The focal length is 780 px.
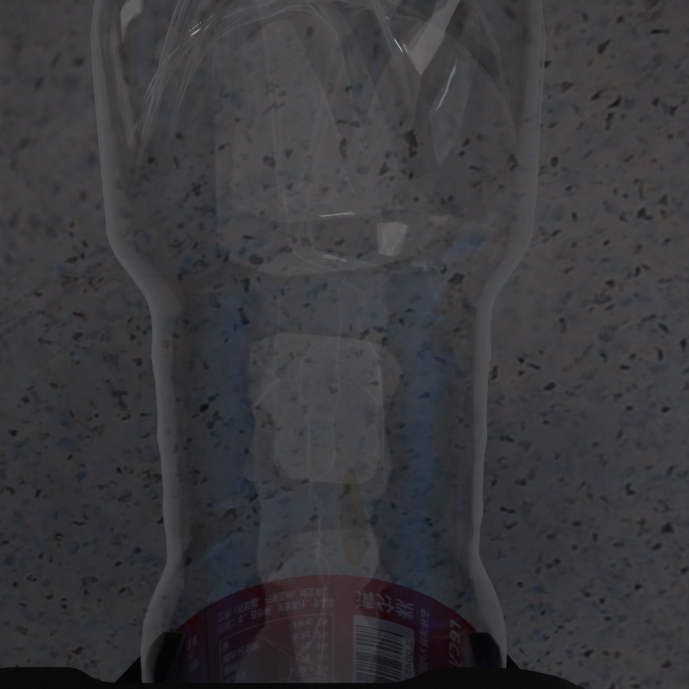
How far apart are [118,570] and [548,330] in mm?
139

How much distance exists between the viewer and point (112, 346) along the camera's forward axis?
203 millimetres

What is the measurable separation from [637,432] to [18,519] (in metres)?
0.174

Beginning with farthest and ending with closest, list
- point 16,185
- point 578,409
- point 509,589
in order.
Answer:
point 509,589 > point 578,409 > point 16,185

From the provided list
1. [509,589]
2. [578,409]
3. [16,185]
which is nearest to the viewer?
[16,185]

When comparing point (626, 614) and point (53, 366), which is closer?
point (53, 366)

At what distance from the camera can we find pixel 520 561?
9.01 inches

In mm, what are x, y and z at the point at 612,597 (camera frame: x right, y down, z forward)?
(80, 76, 234)

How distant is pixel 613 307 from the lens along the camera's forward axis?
0.202m

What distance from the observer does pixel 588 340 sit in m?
0.205

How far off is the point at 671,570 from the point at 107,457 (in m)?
0.166

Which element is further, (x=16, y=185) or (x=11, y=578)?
(x=11, y=578)

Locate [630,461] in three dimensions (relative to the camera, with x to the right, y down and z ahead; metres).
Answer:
(0.080, 0.033, 0.218)

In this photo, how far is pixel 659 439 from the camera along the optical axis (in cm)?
21.6

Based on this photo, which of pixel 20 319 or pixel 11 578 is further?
pixel 11 578

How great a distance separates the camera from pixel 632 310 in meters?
0.203

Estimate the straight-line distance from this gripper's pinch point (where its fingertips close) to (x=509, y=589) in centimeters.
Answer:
10.0

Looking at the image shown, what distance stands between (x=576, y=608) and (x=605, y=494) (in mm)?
39

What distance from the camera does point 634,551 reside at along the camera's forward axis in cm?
22.9

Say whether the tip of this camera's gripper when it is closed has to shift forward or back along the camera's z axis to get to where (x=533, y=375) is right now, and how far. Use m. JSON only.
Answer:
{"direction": "forward", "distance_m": 0.059}

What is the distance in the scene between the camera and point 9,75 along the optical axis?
0.588ft

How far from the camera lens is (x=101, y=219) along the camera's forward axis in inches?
7.53

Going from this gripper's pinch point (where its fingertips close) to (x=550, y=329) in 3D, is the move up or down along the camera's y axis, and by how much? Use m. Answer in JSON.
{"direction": "up", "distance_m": 0.063}

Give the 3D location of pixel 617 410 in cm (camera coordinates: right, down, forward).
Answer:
(7.4, 1.8, 21.3)

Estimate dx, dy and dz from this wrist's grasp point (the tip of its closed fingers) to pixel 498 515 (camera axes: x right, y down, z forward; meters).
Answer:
(0.049, -0.010, 0.074)

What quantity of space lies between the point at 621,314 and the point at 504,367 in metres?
0.033

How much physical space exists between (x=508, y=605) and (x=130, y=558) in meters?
0.112
